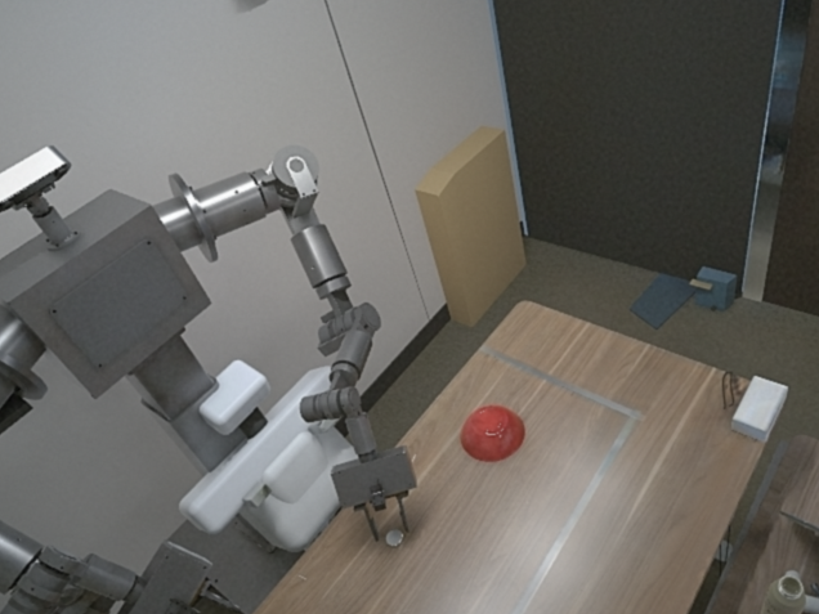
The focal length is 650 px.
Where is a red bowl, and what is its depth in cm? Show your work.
Location: (500, 434)
Edges: (470, 455), (514, 412)
Size in the image = √((514 − 470)² + (455 − 412)²) = 62 px
Actual size ≈ 14.7 cm
Depth = focal length × actual size / size in the image = 650 × 14.7 / 62 = 154.1 cm
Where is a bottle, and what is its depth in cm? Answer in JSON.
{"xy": [793, 601], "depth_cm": 115.4}
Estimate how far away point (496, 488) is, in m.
1.471
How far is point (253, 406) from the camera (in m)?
1.666
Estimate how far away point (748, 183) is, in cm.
249.4
